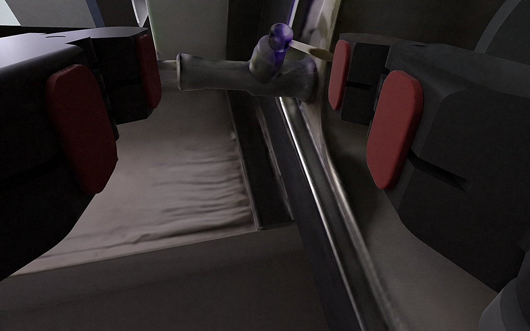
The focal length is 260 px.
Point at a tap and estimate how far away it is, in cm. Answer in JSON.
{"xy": [262, 79], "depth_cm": 23.1}
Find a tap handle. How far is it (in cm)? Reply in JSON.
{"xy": [282, 35], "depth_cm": 19.0}
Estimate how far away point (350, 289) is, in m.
0.204
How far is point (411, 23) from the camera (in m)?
0.212
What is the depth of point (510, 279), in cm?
5.6
